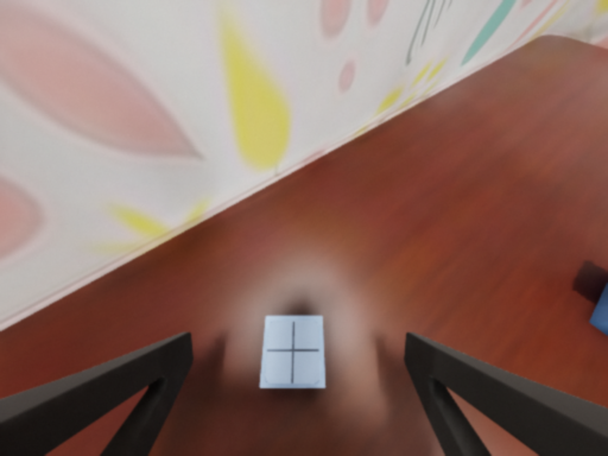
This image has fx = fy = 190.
distance the light blue square brick at (x=293, y=342) to the point at (x=545, y=211):
24 centimeters.
true distance the point at (x=500, y=170) to the point at (x=201, y=350):
29 centimeters.
spatial distance the point at (x=242, y=209) to the point at (x=93, y=401):
13 centimeters.
the light blue square brick at (x=293, y=342) z distance from camera:
9 centimeters.
camera proximity the point at (x=463, y=190) vs the point at (x=93, y=401):
The point at (x=93, y=401).
